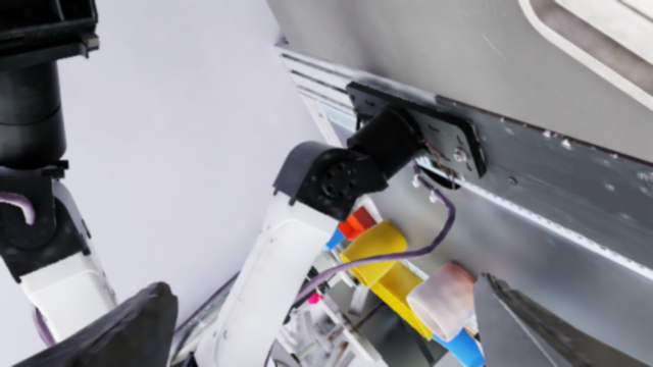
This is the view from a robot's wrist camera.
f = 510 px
Prompt: I need to know whether pixel 575,62 is less than 20 inches from the hand's fingertips.
Response: Yes.

Prompt: Is pixel 447,13 less than 8.3 inches away from the gripper tips or not?
Response: No.

Prompt: I need the approach-axis distance from the fingertips to pixel 504,58. Answer in inches. Roughly is fine. Write numbers in words.
Response: Ten inches.

Prompt: Sideways move to line up with pixel 504,58, please. Answer in inches. Roughly is fine. Write numbers in words.
Response: Five inches to the right.

